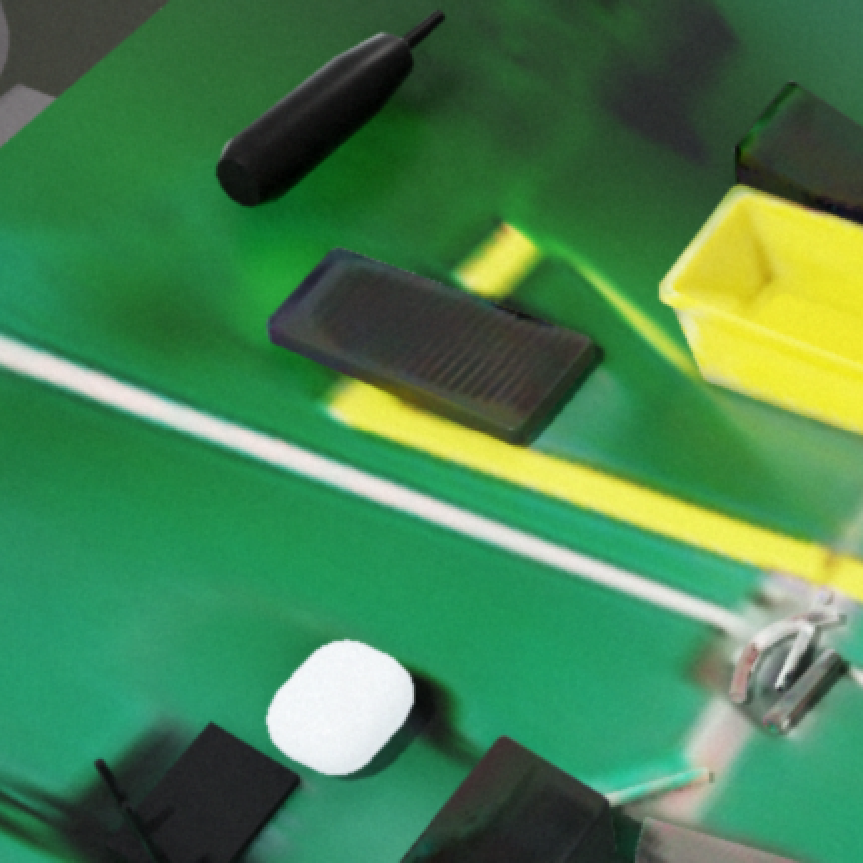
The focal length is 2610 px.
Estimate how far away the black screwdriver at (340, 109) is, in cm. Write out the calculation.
Actual size ~ 4.0 cm
Edge pixels: (311, 75), (357, 130)
Size in the image = sqrt((357 - 311)**2 + (130 - 75)**2) = 72 px
Depth = focal length * actual size / size in the image = 2610 * 4.0 / 72 = 145.0 cm
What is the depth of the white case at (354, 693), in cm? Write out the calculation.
Actual size ~ 6.3 cm
Edge pixels: (291, 757), (391, 657)
Size in the image = sqrt((391 - 291)**2 + (757 - 657)**2) = 141 px
Depth = focal length * actual size / size in the image = 2610 * 6.3 / 141 = 116.6 cm
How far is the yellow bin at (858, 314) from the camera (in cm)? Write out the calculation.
Actual size ~ 10.8 cm
Edge pixels: (788, 409), (850, 221)
Size in the image = sqrt((850 - 788)**2 + (409 - 221)**2) = 198 px
Depth = focal length * actual size / size in the image = 2610 * 10.8 / 198 = 142.4 cm
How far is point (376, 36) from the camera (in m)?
1.54
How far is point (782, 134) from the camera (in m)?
1.46
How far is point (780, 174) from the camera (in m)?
1.44
